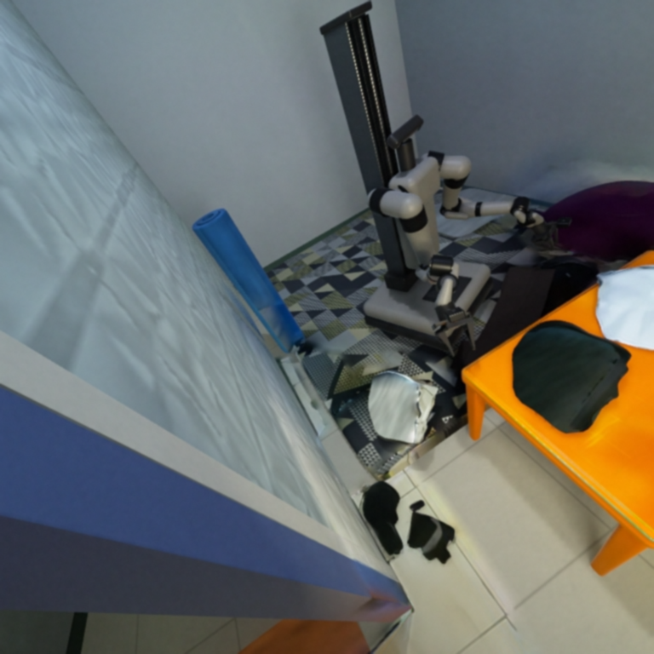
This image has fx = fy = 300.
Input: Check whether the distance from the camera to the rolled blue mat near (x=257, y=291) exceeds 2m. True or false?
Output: false
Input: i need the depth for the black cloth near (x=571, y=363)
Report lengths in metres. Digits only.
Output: 0.77
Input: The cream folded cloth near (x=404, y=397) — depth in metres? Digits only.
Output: 1.18
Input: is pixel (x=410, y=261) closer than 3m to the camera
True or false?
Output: true
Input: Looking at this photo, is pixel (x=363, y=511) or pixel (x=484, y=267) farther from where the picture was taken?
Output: pixel (x=484, y=267)
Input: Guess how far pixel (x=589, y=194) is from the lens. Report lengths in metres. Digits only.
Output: 1.49
